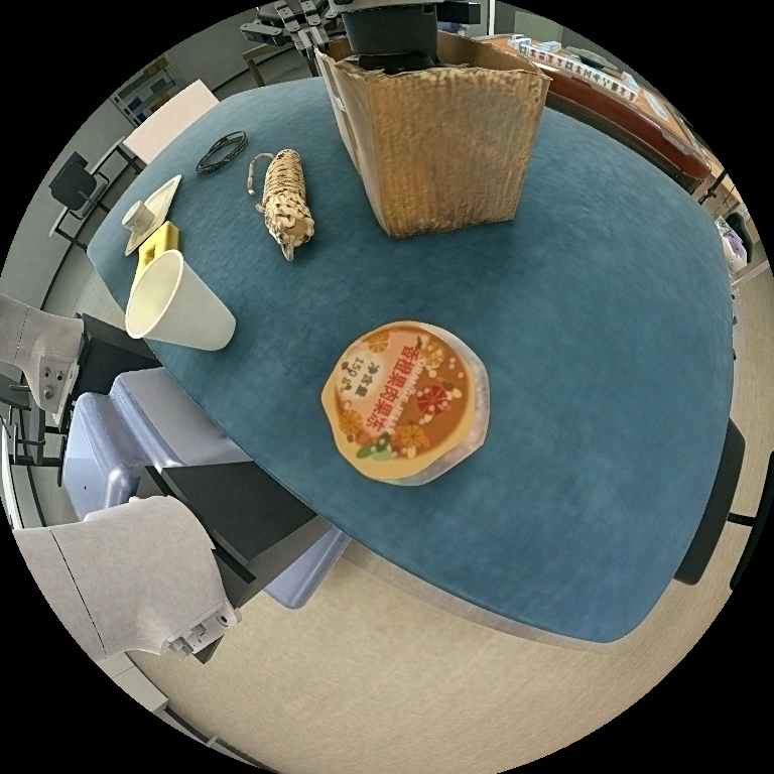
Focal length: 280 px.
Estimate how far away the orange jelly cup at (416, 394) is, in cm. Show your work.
True span ≈ 9.0 cm
Edges: (337, 448), (476, 355)
Span in the image = √((476 − 337)² + (448 − 355)²) = 167 px
Distance from the camera = focal length × true span ÷ span in the image = 280 × 9.0 ÷ 167 = 15.1 cm
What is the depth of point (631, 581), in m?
0.141
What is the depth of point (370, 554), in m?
0.872
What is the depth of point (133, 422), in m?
0.290
